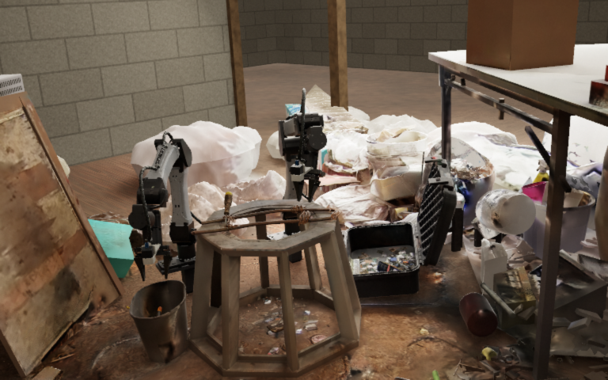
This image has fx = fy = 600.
real distance the grey-brown container at 164,332 to the black parts case at 357,237 (feet) = 2.9
farther of the spot at 250,299 and the tapered stand at 227,302 = spot at 250,299
farther object (the maroon can at 472,303 | the black parts case at 357,237) = black parts case
depth of the spot at 459,194 (feet) = 7.5
deeper object, the grey-brown container at 164,332 vs the spot at 454,159 = spot at 454,159
straight-line distance the spot at 250,299 to the maroon can at 472,303 (feet) = 2.4
depth of the spot at 328,242 (feet) = 5.6
3D dist the tapered stand at 227,302 to the spot at 459,194 (feet) = 3.5
